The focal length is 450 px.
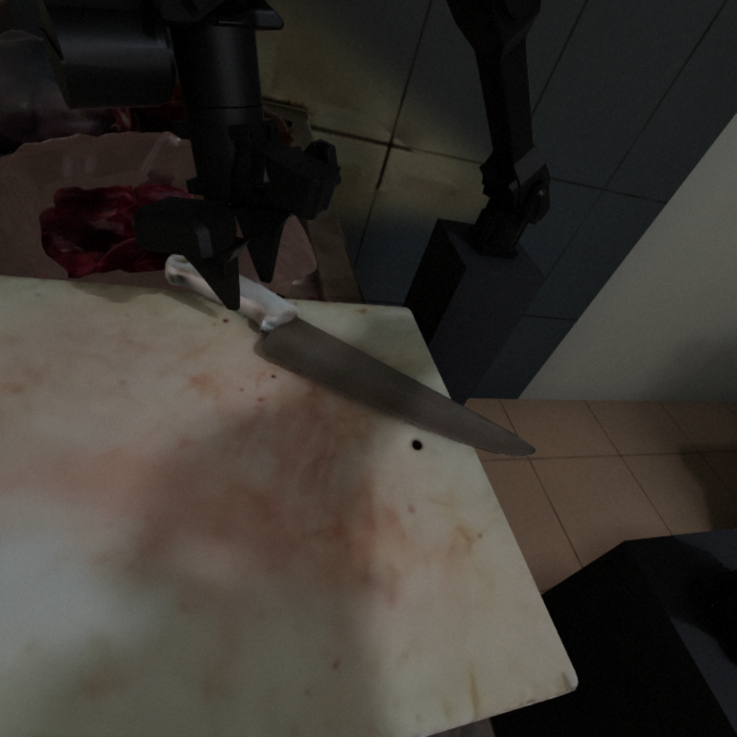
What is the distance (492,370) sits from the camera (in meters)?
1.728

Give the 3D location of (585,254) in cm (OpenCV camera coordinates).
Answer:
(66.8, -34.9, 138.5)

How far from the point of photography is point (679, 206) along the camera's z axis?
131.9 centimetres

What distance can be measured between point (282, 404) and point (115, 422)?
0.121m

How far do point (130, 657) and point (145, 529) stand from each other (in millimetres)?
69

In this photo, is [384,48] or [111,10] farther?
[384,48]

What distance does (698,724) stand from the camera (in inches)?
12.75

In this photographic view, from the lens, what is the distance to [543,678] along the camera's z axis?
0.910ft

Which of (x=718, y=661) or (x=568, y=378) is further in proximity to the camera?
(x=568, y=378)

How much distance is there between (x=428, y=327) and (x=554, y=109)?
681mm

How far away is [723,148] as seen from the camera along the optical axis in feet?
3.942

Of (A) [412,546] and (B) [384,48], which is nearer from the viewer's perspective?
(A) [412,546]

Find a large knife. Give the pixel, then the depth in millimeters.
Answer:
(370, 377), 412 millimeters

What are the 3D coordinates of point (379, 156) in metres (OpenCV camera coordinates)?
(0.025, -0.488, 1.040)

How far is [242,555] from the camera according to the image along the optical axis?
0.928ft

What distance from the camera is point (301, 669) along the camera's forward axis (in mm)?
249

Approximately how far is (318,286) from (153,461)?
284 millimetres

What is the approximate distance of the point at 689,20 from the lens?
0.955 metres
